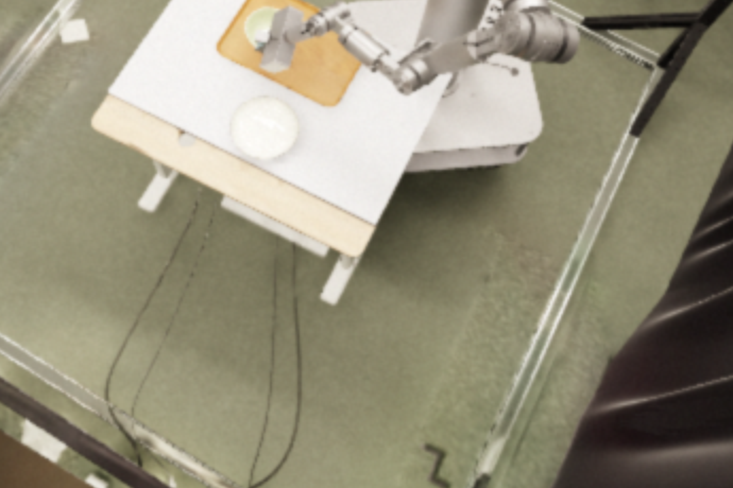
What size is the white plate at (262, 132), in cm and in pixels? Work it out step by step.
Physical size ≈ 17.7 cm
Edges: (241, 150), (287, 103)
Apparent size = sqrt((287 - 241)^2 + (150 - 103)^2) = 66 px
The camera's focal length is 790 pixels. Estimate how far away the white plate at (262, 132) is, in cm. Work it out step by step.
Distance = focal length * physical size / apparent size = 790 * 17.7 / 66 = 211.9 cm
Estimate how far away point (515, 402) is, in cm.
249.0
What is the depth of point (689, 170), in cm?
285.5
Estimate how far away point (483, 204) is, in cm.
276.4
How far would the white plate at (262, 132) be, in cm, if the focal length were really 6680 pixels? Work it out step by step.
Distance = focal length * physical size / apparent size = 6680 * 17.7 / 66 = 1791.5 cm
